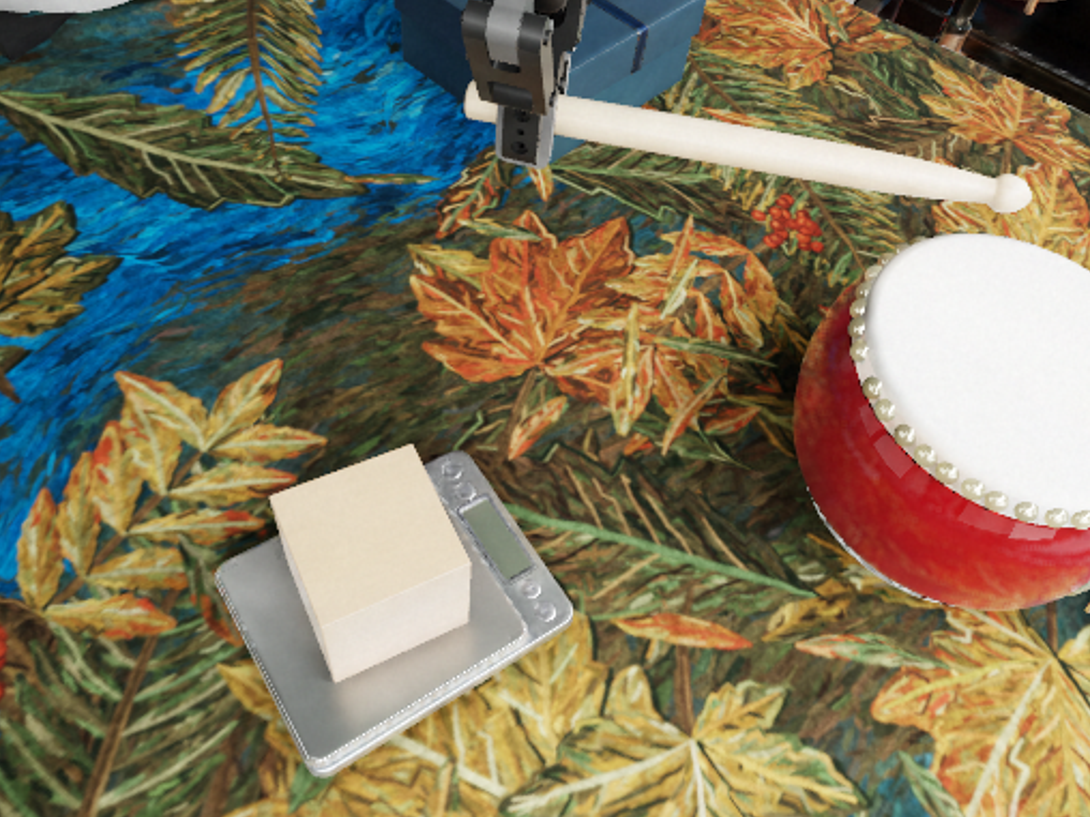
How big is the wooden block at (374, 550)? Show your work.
Physical size ~ 8.2 cm
Endpoints: (343, 469), (412, 647)
Size in the image = sqrt((412 - 343)**2 + (647 - 469)**2) = 191 px
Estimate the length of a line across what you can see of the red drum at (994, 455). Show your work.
Physical size ~ 18.2 cm
Endpoints: (947, 604), (1058, 255)
Size in the image = sqrt((1058 - 947)**2 + (604 - 255)**2) = 366 px
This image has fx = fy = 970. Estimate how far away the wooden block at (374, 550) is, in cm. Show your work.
Depth = focal length * physical size / size in the image = 970 * 8.2 / 191 = 41.6 cm
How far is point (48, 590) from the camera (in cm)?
42.1
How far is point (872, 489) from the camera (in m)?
0.432
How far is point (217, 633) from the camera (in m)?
0.420
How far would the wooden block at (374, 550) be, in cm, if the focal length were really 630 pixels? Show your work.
Depth = focal length * physical size / size in the image = 630 * 8.2 / 191 = 27.0 cm
